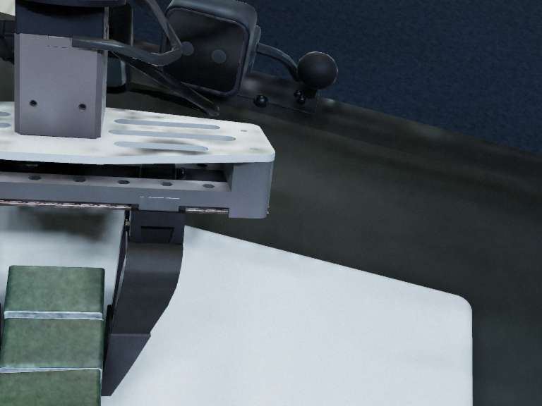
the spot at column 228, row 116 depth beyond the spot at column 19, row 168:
152 millimetres.
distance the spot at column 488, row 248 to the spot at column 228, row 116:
159 millimetres.
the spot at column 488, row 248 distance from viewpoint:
418 millimetres.
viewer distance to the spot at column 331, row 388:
340 millimetres.
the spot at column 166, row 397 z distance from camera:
323 millimetres.
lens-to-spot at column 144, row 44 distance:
459 millimetres.
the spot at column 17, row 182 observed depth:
264 millimetres.
